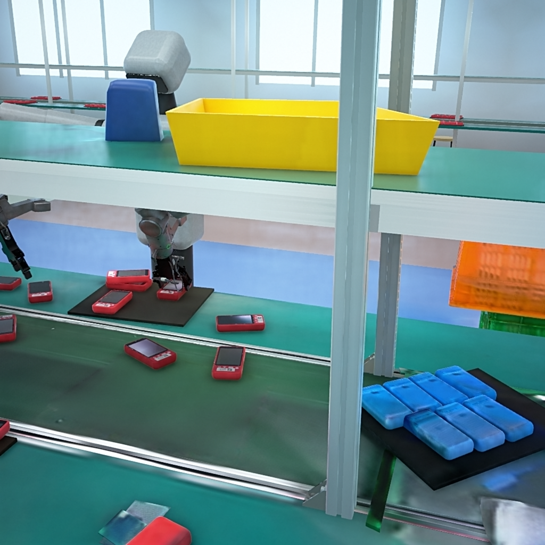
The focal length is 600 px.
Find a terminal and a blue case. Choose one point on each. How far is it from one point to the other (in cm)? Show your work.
Terminal: pixel (241, 320), depth ≈ 151.6 cm
Blue case: pixel (381, 411), depth ≈ 110.2 cm
Gap across the image ≈ 30.7 cm
Depth gap = 151.6 - 110.2 = 41.4 cm
Distance = sqrt(gap across the image^2 + depth gap^2) = sqrt(30.7^2 + 41.4^2) = 51.5 cm
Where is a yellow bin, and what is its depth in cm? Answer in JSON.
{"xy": [259, 144], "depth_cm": 84.7}
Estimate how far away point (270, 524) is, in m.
0.88
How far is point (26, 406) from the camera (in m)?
1.16
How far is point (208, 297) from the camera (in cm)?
170.9
